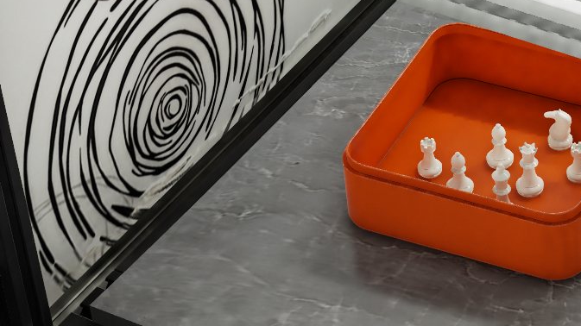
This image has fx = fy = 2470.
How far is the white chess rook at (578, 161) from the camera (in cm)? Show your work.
Real span ≈ 3.0 cm
Edge pixels: (578, 142), (578, 182)
Apparent span = 182 - 142 = 40 px
Depth = focal length × real span / apparent span = 2470 × 3.0 / 40 = 185.2 cm
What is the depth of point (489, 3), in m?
1.314
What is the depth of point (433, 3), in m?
1.325
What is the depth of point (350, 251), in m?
1.770
